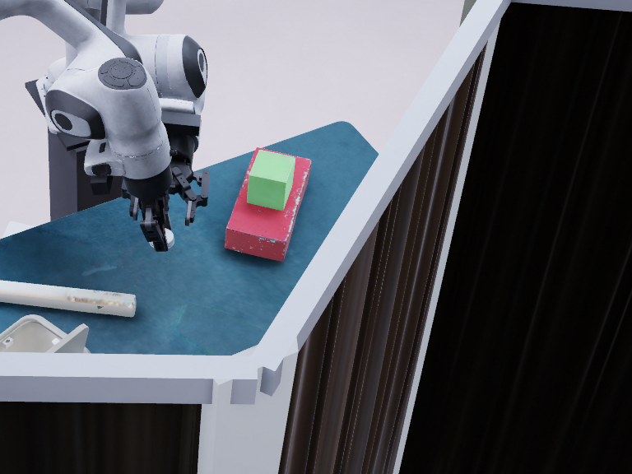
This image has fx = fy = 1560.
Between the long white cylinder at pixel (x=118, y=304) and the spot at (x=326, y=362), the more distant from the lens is the long white cylinder at pixel (x=118, y=304).
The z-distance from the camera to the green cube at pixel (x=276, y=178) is 2.8 m.
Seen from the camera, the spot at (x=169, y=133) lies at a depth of 2.6 m.
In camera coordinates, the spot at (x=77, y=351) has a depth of 2.4 m.
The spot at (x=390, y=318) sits 1.7 m from the camera.
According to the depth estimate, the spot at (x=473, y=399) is 2.2 m from the camera.
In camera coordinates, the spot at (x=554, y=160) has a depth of 1.9 m.
